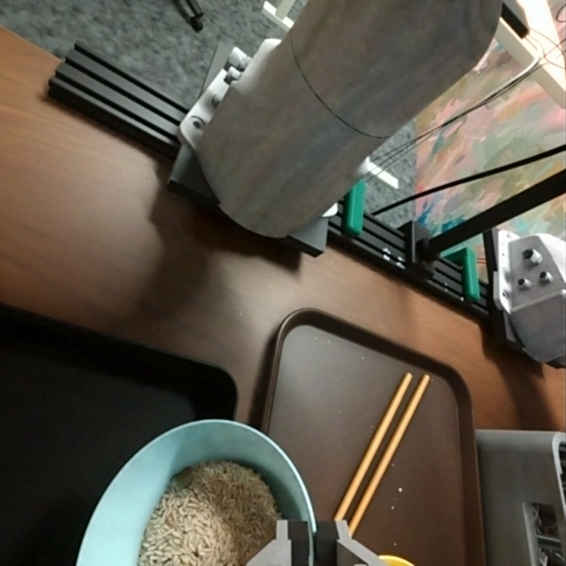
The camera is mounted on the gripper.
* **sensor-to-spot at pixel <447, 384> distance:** 0.488 m.
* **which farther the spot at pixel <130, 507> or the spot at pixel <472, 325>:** The spot at pixel <472, 325>.
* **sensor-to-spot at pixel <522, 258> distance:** 0.572 m.
